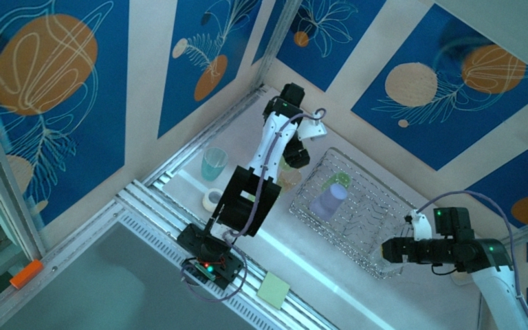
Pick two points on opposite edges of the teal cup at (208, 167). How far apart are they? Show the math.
Real size ≈ 6.7 cm
Edges: (201, 164), (221, 173)
Apparent size = √((221 − 201)² + (173 − 164)²) = 22 px
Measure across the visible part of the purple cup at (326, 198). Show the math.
Real size ≈ 7.3 cm
Edges: (320, 193), (338, 207)
Apparent size = √((338 − 320)² + (207 − 193)²) = 23 px
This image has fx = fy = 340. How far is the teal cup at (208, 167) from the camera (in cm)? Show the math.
Distance from the camera = focal length × real size ÷ apparent size = 340 × 6.7 ÷ 22 = 103.5 cm
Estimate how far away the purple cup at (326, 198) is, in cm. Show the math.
Distance from the camera = focal length × real size ÷ apparent size = 340 × 7.3 ÷ 23 = 107.9 cm
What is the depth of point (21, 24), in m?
0.420
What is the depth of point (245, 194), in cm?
114.5
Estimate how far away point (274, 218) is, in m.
1.133
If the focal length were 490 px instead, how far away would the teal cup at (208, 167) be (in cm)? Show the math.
Distance from the camera = focal length × real size ÷ apparent size = 490 × 6.7 ÷ 22 = 149.2 cm
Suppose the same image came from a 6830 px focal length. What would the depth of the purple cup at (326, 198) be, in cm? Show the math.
Distance from the camera = focal length × real size ÷ apparent size = 6830 × 7.3 ÷ 23 = 2167.8 cm
